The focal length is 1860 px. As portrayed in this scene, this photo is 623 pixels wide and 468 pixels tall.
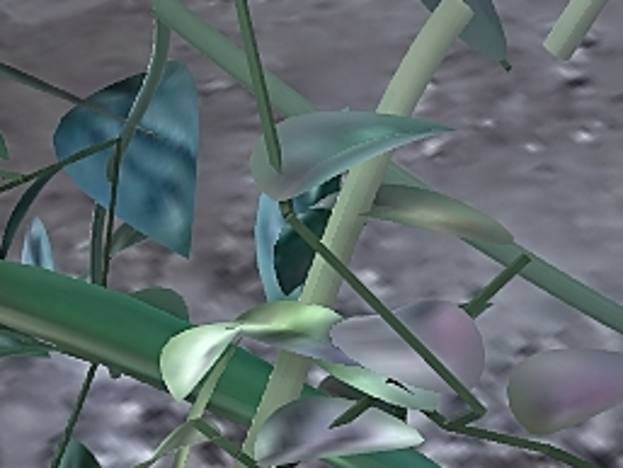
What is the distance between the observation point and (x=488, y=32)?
1.055 feet

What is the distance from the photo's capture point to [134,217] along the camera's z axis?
1.439 ft

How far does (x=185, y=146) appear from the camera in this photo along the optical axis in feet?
1.436

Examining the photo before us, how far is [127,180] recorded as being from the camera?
42.8cm

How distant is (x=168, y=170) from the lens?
17.18 inches

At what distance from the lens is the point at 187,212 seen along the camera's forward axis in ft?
1.483

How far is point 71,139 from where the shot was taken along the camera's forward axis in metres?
0.403

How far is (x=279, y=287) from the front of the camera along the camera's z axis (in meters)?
0.510

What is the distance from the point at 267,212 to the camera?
20.52 inches
